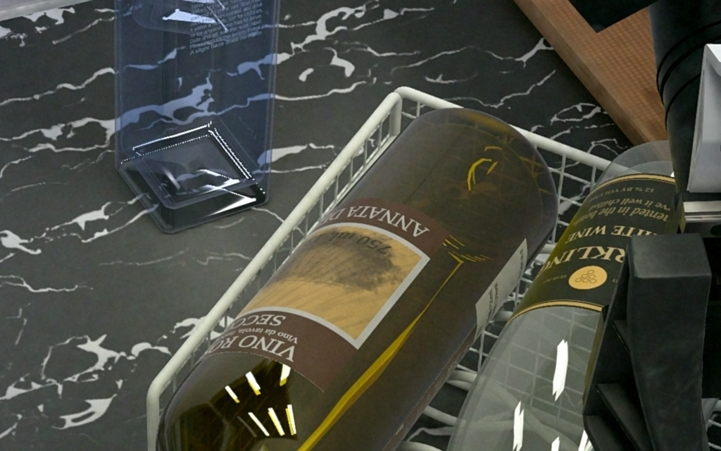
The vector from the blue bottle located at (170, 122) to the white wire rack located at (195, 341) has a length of 9.4 in.
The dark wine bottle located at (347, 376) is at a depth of 36.4 in.
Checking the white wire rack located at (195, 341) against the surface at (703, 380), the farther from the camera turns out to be the white wire rack located at (195, 341).
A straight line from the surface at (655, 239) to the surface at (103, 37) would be 26.8 in long.
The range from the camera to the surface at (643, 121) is 51.0 in.
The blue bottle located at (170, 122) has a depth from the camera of 46.9 in.
